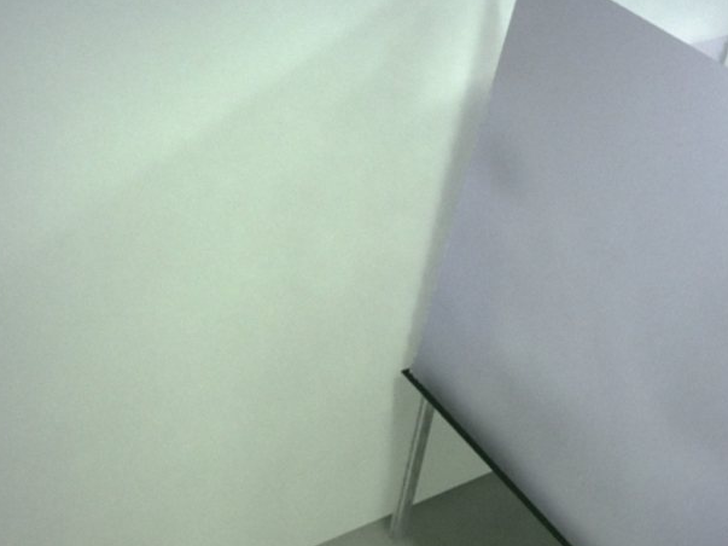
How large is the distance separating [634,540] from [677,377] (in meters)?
0.459

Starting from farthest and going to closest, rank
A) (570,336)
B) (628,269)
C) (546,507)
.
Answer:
(546,507)
(570,336)
(628,269)

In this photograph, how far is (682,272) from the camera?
92.83 inches

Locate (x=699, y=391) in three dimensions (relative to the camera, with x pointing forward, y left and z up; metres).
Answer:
(2.382, -0.704, -0.249)

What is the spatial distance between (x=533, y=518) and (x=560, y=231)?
154.2 cm

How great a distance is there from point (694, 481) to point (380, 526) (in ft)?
4.970

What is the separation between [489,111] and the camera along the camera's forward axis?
2804mm

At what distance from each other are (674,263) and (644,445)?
0.447 m

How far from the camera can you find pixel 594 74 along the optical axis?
2468 mm

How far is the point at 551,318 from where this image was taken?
9.030 feet

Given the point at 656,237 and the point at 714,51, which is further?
the point at 714,51

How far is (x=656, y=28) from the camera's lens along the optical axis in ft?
7.523

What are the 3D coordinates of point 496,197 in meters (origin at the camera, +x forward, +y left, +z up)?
(2.843, -0.331, 0.188)

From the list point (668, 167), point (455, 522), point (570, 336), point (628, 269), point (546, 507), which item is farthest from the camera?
point (455, 522)

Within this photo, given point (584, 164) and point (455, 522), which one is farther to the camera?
point (455, 522)

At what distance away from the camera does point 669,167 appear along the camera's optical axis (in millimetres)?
2333

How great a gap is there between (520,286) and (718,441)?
0.662 meters

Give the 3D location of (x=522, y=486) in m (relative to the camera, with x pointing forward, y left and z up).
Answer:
(2.986, -0.414, -0.557)

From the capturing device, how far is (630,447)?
2599 millimetres

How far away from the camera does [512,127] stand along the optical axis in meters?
2.740

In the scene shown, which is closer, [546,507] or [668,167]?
[668,167]

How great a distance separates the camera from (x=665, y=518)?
8.354 feet

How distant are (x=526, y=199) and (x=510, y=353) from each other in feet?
1.377
